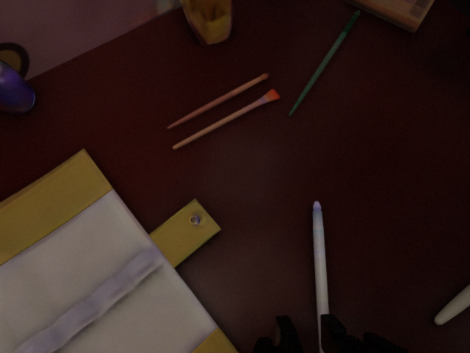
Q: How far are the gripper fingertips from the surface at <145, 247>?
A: approx. 12.3 centimetres
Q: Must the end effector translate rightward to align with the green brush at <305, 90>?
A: yes
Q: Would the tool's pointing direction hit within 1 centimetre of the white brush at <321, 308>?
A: no
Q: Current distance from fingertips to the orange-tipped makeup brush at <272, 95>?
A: approx. 19.8 centimetres
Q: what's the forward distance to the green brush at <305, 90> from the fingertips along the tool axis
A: approx. 12.2 centimetres
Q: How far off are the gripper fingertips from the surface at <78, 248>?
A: approx. 16.3 centimetres
